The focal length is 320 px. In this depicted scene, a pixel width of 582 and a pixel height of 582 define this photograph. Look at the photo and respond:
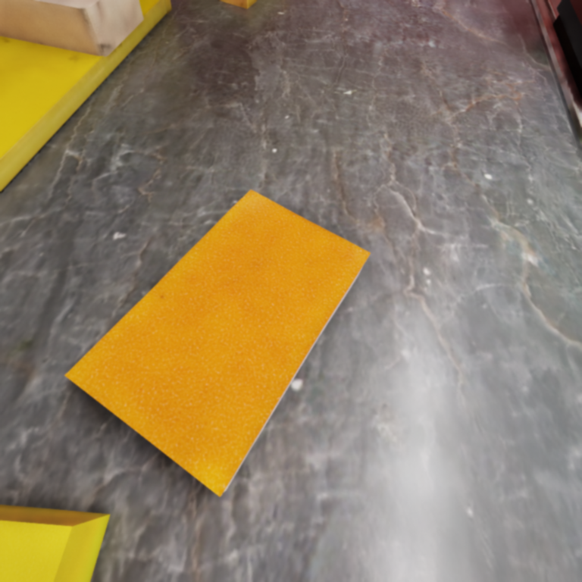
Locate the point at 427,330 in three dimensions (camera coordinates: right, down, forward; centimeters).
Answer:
(6.8, 1.9, 15.9)

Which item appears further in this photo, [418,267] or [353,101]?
[353,101]

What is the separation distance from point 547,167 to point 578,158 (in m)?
0.033

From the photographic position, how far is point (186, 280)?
13.6 centimetres

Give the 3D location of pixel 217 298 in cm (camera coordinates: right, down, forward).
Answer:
(-3.1, 0.3, 13.4)

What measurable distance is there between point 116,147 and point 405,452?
235mm

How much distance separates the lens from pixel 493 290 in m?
0.173

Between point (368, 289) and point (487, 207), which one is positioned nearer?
point (368, 289)

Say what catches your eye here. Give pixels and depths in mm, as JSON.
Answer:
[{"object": "orange cleaning sponge", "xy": [187, 390], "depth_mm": 115}]

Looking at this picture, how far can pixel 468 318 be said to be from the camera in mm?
164

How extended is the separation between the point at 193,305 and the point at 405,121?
0.709 feet

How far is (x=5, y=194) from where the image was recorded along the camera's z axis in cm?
17.8

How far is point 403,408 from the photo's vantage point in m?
0.139

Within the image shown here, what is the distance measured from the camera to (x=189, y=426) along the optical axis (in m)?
0.109

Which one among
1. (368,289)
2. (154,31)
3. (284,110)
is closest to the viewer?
(368,289)

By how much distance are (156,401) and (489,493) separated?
134 mm

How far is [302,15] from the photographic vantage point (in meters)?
0.314

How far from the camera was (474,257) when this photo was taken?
0.184m
